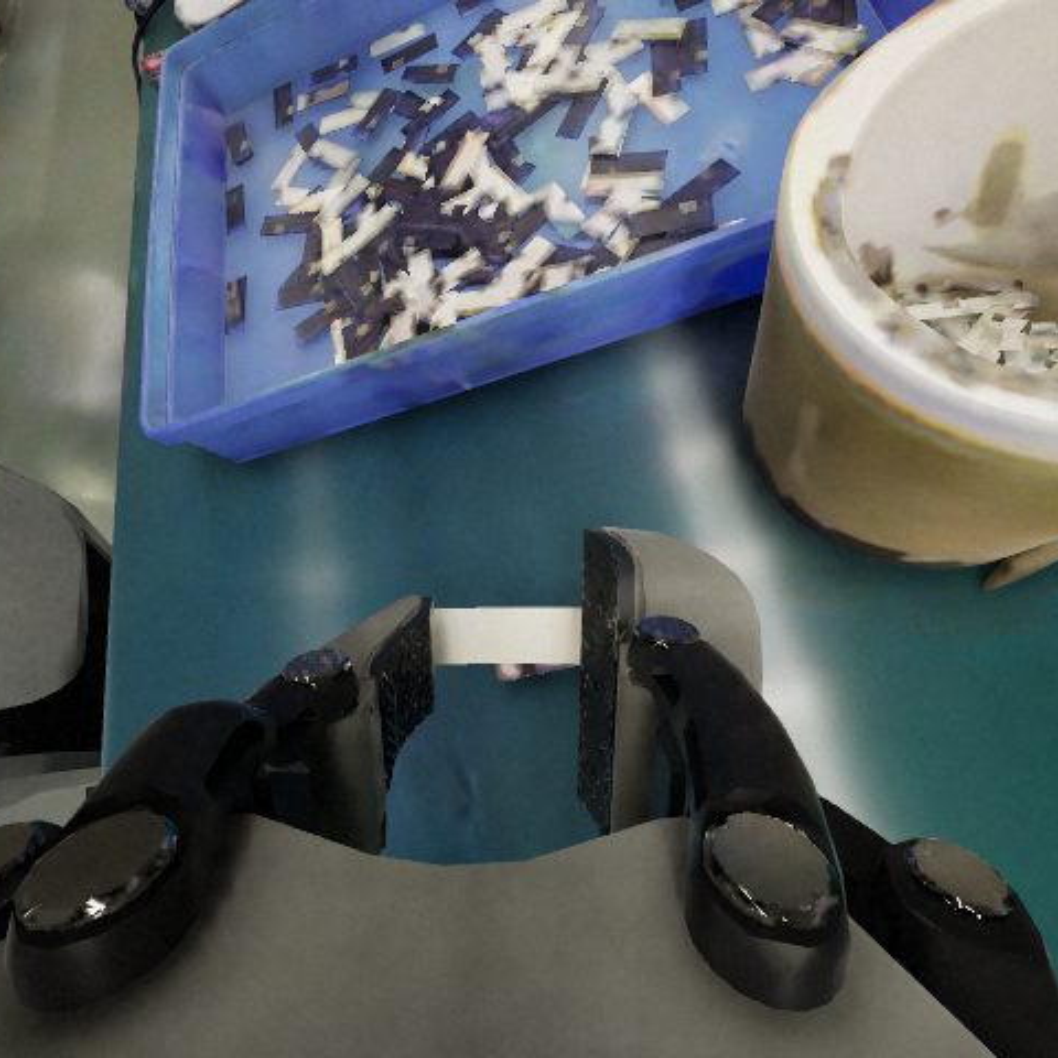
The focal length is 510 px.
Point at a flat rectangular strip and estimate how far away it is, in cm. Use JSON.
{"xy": [810, 36], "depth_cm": 21.0}
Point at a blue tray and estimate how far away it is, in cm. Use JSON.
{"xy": [263, 42], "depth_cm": 28.5}
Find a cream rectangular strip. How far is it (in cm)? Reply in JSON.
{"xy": [510, 199], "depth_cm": 23.3}
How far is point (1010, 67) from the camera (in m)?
0.11
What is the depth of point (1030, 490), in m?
0.10
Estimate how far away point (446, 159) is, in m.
0.25
